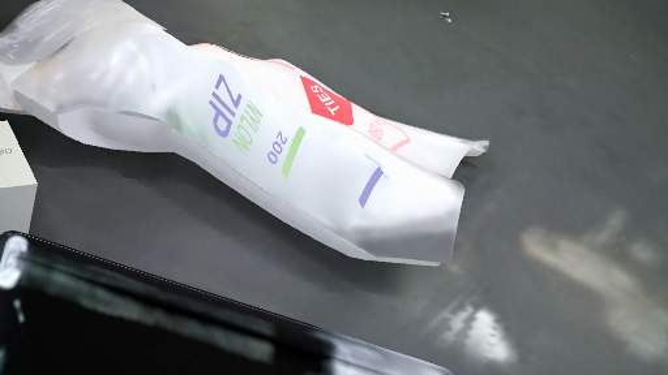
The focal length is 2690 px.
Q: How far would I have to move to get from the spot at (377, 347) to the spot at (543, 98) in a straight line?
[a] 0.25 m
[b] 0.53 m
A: [b]
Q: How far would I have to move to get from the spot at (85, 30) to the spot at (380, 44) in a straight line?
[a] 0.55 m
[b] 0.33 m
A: [b]
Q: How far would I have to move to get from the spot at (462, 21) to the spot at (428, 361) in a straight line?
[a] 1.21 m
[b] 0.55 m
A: [b]
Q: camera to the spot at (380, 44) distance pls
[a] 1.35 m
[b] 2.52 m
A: [b]
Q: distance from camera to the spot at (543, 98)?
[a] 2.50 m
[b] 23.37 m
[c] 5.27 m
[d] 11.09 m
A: [a]
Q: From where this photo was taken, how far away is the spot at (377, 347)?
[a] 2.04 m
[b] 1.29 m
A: [a]
